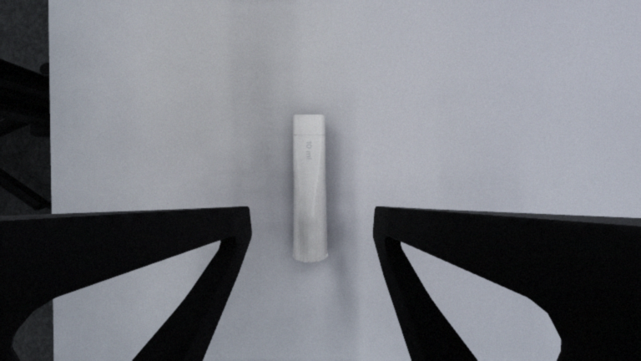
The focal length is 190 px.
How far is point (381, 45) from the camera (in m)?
0.131
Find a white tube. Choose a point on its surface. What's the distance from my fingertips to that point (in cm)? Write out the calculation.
Where the fingertips would meet: pixel (312, 221), depth: about 8.2 cm
White tube: pixel (311, 187), depth: about 11.0 cm
Ahead = object depth - fingertip depth = 11.0 - 8.2 = 2.8 cm
Right of the fingertips: about -0.2 cm
Down from the fingertips: about -1.3 cm
Total distance = sqrt(ahead^2 + right^2 + down^2) = sqrt(2.8^2 + (-0.2)^2 + (-1.3)^2) = 3.1 cm
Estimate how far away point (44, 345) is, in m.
0.759
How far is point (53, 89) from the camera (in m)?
0.130
